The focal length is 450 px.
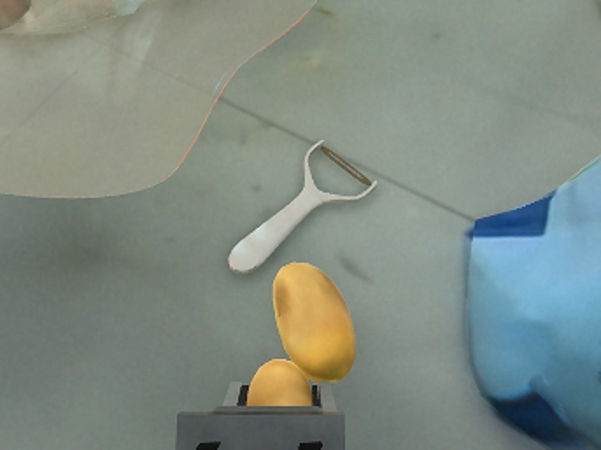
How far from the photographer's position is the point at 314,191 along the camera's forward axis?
1.051 ft

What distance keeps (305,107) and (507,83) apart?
0.17 metres

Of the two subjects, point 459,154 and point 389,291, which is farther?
point 459,154

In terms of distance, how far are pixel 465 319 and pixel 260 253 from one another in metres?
0.14

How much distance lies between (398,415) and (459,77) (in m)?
0.27

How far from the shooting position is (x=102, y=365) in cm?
27.1

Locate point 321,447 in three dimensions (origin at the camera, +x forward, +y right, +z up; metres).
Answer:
(0.067, 0.003, -0.035)

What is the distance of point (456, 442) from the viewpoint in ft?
0.83

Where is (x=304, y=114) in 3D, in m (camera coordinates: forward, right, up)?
(0.361, 0.002, 0.087)

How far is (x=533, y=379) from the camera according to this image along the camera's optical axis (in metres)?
0.23

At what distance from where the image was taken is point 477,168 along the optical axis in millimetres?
339

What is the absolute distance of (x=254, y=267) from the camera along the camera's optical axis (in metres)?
0.29

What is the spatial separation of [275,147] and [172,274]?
4.86 inches

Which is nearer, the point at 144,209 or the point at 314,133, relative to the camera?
the point at 144,209

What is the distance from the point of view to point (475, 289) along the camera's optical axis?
286 millimetres

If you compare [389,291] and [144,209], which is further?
[144,209]

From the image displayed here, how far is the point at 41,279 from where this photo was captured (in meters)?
0.29
